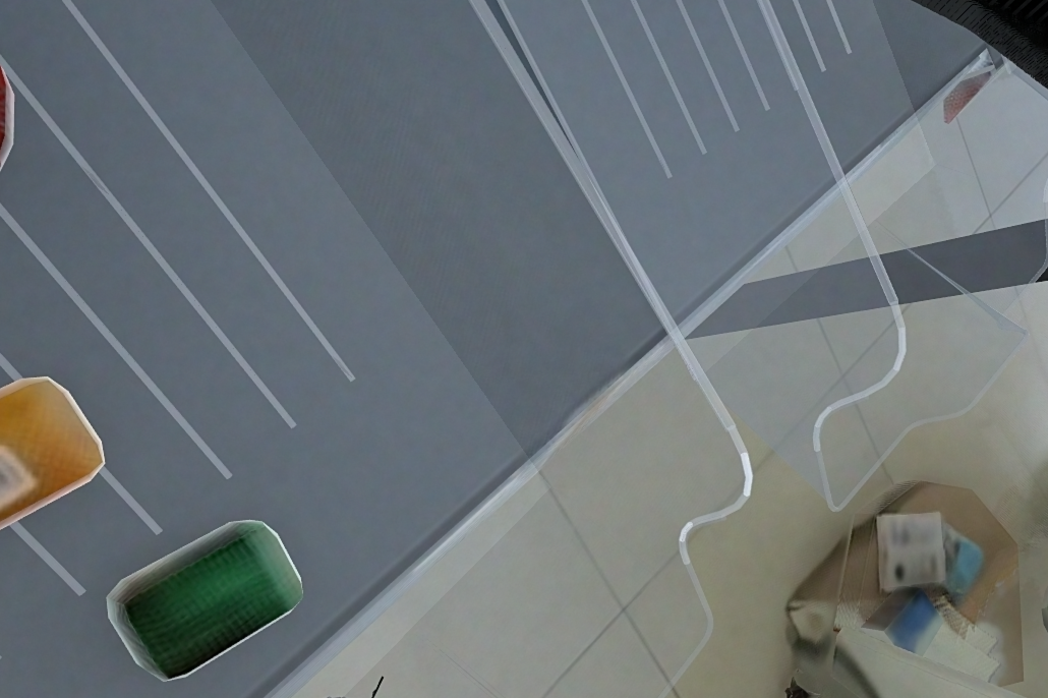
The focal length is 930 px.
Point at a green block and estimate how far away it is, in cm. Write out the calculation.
Position in the image: (218, 570)
Endpoints: (177, 549), (235, 646)
Size in pixels = sqrt((235 - 177)^2 + (646 - 549)^2) = 113 px
Actual size ≈ 2.6 cm
Depth = focal length * actual size / size in pixels = 930 * 2.6 / 113 = 21.4 cm
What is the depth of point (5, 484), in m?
0.18
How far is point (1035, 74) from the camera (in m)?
0.27
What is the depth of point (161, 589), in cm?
19.7
